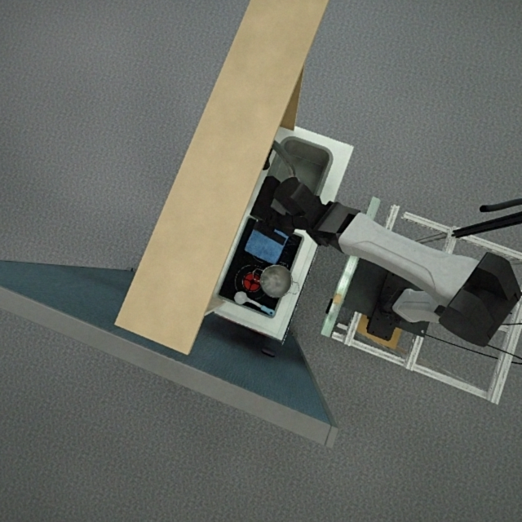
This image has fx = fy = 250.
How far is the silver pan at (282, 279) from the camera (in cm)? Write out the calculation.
Real size ≈ 9.9 cm
Edge pixels: (272, 265), (279, 297)
Size in pixels = √((279 − 272)² + (297 − 265)²) = 33 px
Distance = focal length × real size ÷ size in pixels = 250 × 9.9 ÷ 33 = 75.0 cm
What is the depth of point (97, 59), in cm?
156.5
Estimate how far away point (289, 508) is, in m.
1.31
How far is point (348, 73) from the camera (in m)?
1.50
